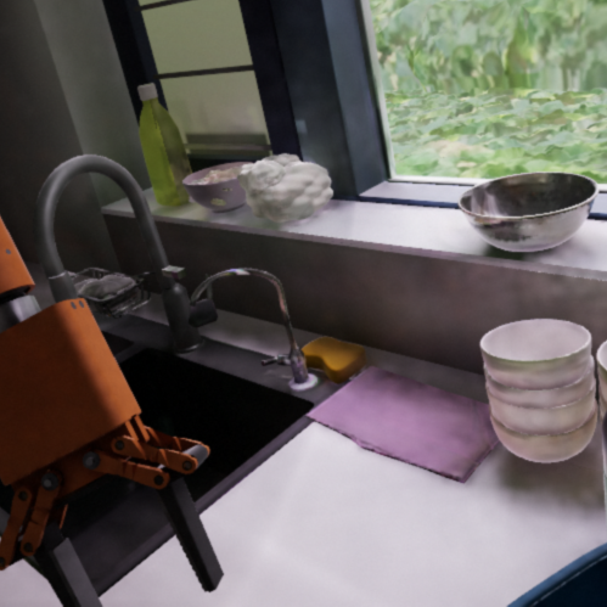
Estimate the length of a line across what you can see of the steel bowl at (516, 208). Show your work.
Actual size ≈ 14.5 cm
Opposite edges: (466, 218), (592, 206)
Size in pixels = sqrt((592 - 466)^2 + (218 - 206)^2) = 127 px
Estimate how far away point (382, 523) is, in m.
0.730
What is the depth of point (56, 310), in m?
0.416
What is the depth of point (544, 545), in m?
0.665
